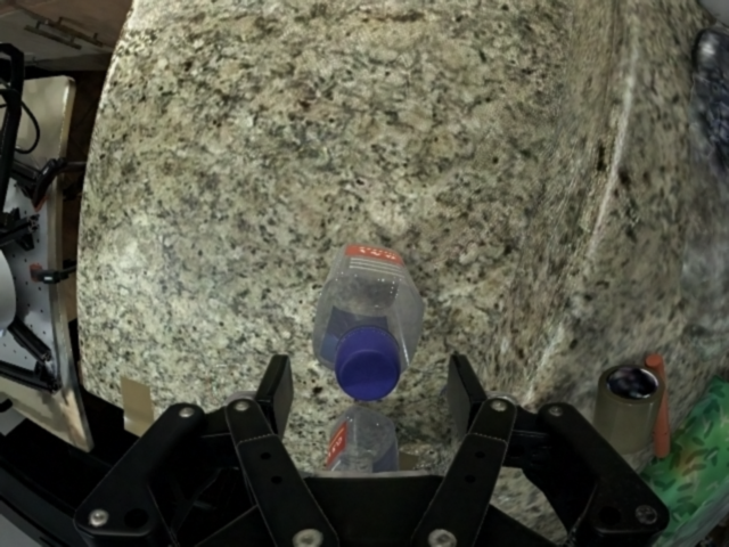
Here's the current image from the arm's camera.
greater camera distance (the drawer at [50, 63], the brown roll at [616, 413])	the drawer
the spot at pixel [113, 401] depth estimate	367mm
sensor-to-spot at pixel [726, 431] distance	185mm
distance camera to the spot at pixel [278, 458]	74mm
the spot at pixel [319, 463] depth from viewpoint	380mm
the spot at pixel [306, 248] depth (from camera)	319mm
viewer distance to the spot at pixel [278, 259]	321mm
